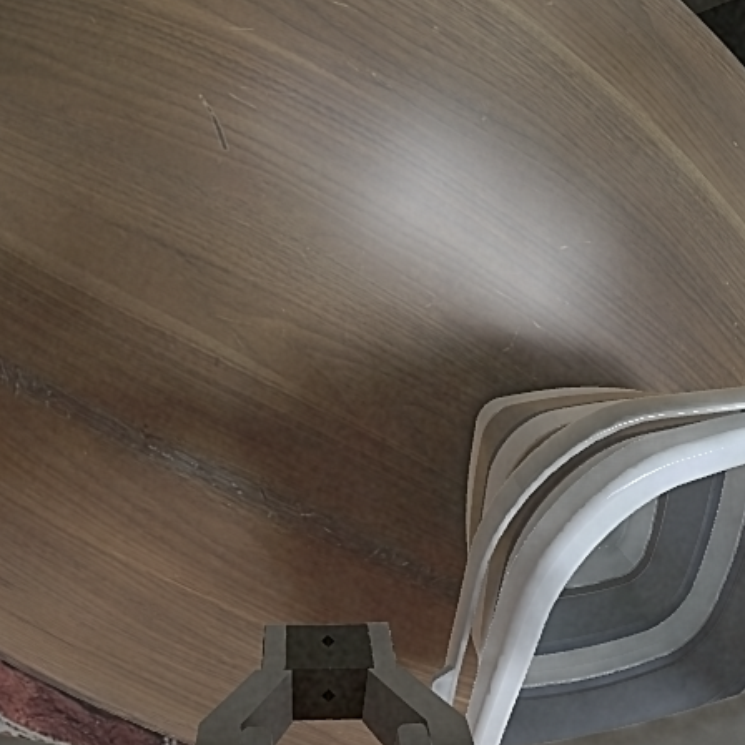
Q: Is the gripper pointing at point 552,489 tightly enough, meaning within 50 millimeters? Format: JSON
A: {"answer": false}
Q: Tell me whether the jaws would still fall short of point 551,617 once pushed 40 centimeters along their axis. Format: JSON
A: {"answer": false}
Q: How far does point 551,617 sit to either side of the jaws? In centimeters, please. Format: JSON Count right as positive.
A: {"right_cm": 16.9}
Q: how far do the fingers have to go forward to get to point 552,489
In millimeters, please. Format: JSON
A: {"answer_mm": 67}
